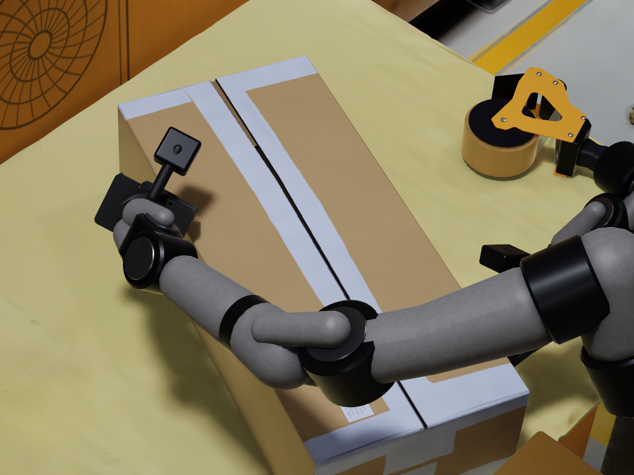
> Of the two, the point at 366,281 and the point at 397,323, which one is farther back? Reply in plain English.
The point at 366,281 is the more distant one.
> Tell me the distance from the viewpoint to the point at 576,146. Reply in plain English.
7.9 feet from the camera.
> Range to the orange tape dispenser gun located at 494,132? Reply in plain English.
I'd estimate 8.0 feet.
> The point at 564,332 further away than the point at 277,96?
No
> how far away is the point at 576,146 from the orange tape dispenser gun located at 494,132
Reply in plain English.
About 0.4 feet.
